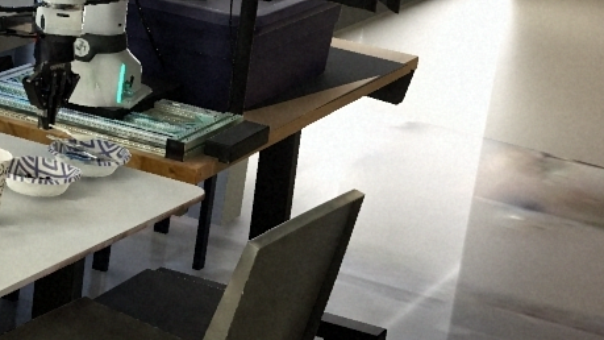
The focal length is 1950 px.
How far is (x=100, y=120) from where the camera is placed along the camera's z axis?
372.1 cm

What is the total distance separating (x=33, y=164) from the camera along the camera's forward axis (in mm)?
3377

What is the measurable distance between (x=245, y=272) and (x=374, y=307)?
7.335 ft

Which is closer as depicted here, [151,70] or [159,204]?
[159,204]

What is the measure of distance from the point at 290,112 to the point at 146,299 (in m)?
0.737

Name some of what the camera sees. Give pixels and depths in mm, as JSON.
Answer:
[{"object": "patterned paper bowl", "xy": [38, 189], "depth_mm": 3271}, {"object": "black furniture leg", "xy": [205, 214], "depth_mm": 5214}]

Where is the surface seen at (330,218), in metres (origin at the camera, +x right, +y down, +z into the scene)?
(0.048, 0.080, 3.265)

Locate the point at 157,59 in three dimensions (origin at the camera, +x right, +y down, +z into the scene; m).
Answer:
(-0.297, -0.226, 4.005)

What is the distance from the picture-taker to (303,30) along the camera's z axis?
4.193 meters

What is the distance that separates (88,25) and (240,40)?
12.49 inches

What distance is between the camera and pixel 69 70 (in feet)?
11.194

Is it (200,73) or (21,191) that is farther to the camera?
(200,73)

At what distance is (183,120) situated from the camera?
12.698 ft

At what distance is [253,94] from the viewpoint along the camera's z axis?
4066 mm

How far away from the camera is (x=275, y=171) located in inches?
188.98

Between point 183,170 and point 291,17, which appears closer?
point 183,170

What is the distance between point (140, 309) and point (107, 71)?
0.929 metres

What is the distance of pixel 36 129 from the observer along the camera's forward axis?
12.291 ft
